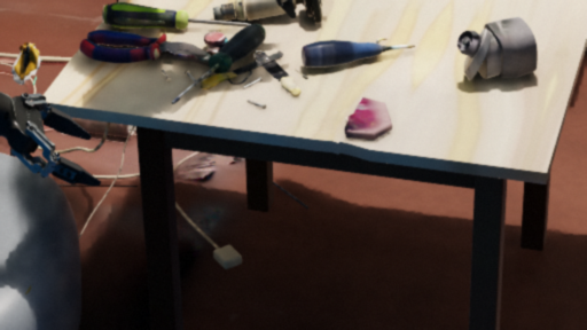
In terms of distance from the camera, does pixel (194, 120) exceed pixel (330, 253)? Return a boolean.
False

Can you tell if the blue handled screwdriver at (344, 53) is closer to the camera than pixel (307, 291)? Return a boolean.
True

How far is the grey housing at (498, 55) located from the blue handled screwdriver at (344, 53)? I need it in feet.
About 0.7 feet.

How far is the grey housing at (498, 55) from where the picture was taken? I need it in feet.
About 8.2 feet.

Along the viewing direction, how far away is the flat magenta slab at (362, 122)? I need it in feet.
About 8.0 feet.

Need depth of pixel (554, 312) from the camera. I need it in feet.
About 9.6 feet.

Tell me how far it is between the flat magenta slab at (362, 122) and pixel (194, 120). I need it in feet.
About 0.7 feet.

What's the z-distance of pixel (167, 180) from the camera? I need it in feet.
About 8.5 feet.

